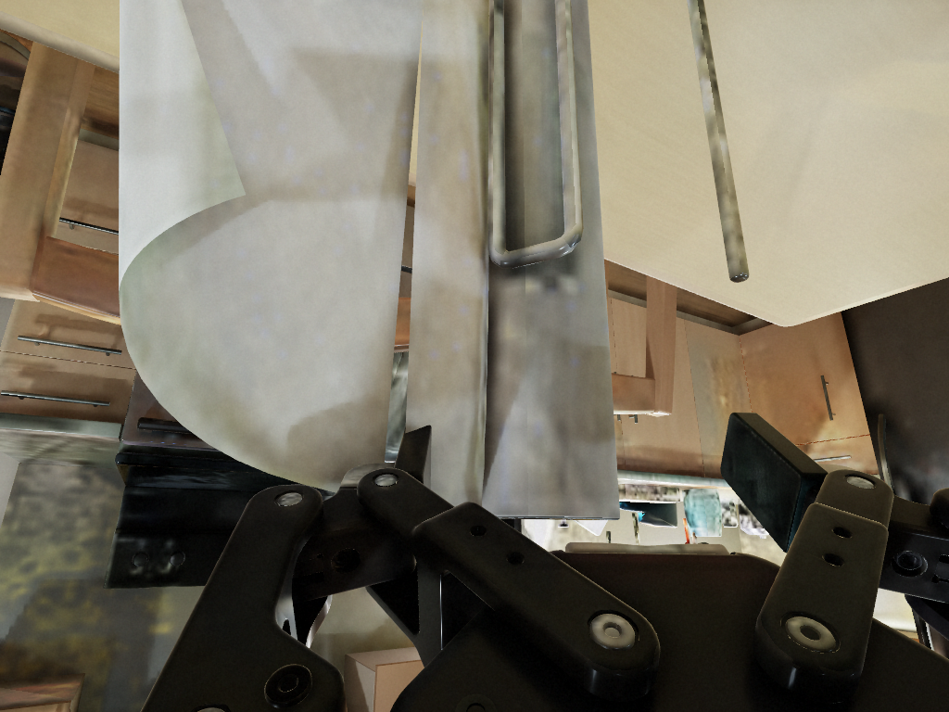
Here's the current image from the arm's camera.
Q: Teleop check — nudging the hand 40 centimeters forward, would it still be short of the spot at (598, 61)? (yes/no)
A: no
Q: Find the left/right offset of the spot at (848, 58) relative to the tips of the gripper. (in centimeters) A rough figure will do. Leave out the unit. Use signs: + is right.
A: 20
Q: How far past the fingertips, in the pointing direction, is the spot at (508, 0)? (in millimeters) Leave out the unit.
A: 74
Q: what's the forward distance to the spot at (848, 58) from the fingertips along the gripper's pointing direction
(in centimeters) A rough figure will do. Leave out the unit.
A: 22
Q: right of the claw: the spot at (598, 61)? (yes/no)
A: yes
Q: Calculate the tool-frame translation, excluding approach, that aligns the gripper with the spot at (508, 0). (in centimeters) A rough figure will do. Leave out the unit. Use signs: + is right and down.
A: -2, -14
